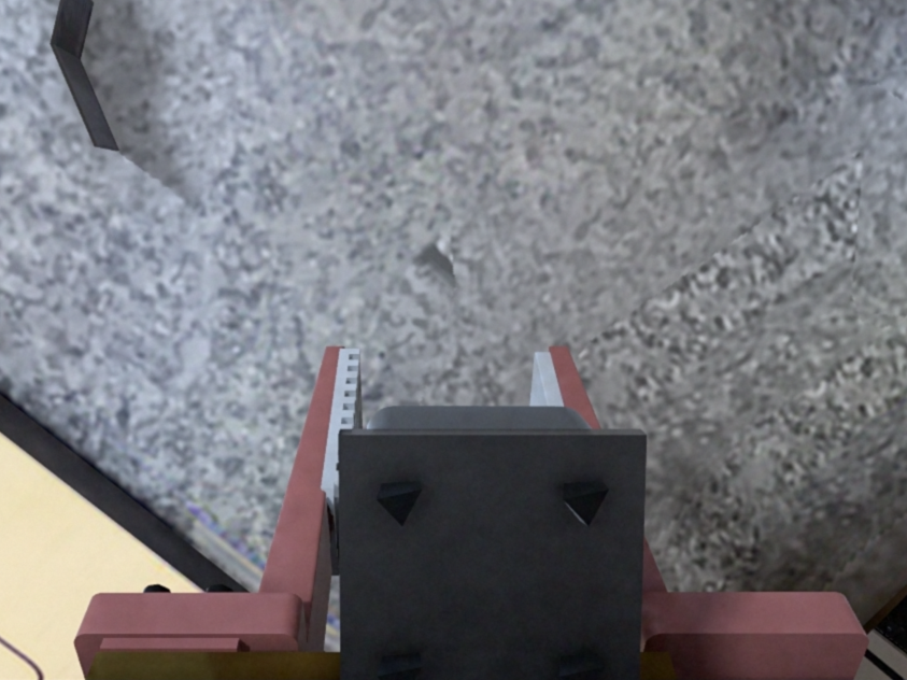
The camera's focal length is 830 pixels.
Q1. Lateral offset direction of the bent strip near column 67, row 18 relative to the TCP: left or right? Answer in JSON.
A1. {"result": "left"}

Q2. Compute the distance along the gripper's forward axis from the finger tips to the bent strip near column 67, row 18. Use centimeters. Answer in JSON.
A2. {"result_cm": 6.6}

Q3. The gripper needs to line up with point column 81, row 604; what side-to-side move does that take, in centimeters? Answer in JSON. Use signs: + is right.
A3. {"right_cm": -9.4}

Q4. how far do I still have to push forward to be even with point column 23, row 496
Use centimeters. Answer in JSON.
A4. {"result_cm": 1.9}

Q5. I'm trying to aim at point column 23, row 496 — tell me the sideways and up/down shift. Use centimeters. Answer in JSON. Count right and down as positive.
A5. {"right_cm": -10.7, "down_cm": 4.8}

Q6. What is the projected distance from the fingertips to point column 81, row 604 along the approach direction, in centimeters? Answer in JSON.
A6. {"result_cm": 0.9}

